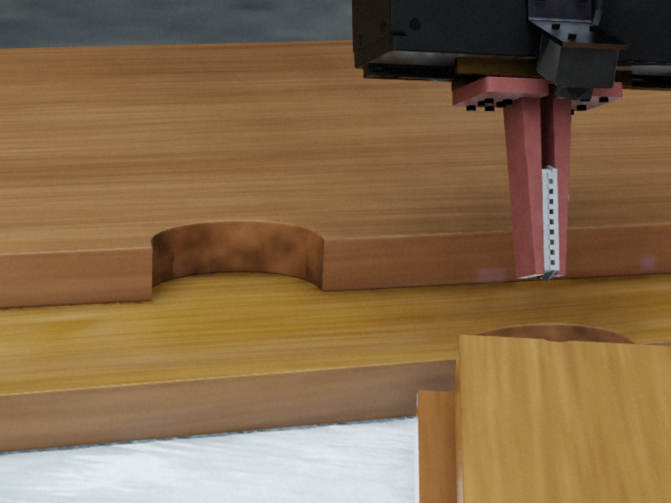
<question>What's the distance to pixel (150, 347) from the camera position?</question>
<answer>around 0.973 m</answer>
<question>Estimate the distance between the camera and pixel (391, 211).</question>
<answer>around 1.069 m</answer>
<question>Depth to pixel (580, 16), please.</question>
<answer>around 0.949 m</answer>
